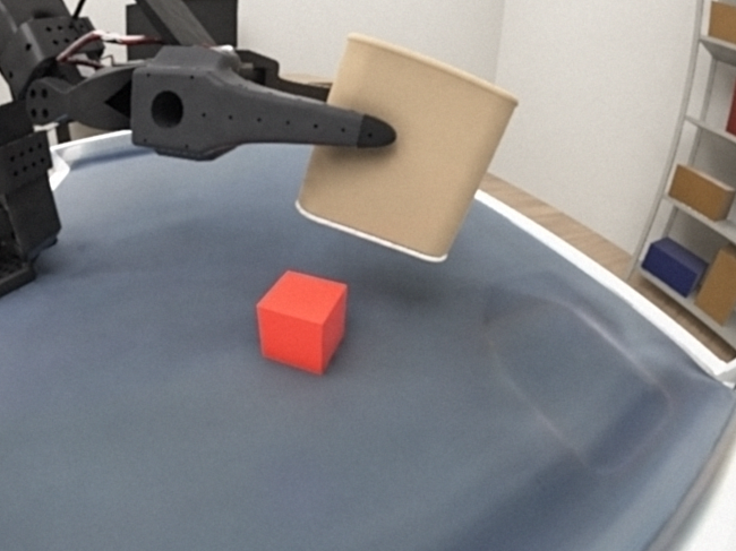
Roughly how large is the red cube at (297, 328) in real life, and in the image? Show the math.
Actual size ~ 4.1 cm
Edge pixels: (289, 364), (310, 277)
Apparent size = sqrt((310 - 289)**2 + (364 - 277)**2) = 89 px
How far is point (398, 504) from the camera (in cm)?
11.6
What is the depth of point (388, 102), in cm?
13.2
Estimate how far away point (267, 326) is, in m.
0.160
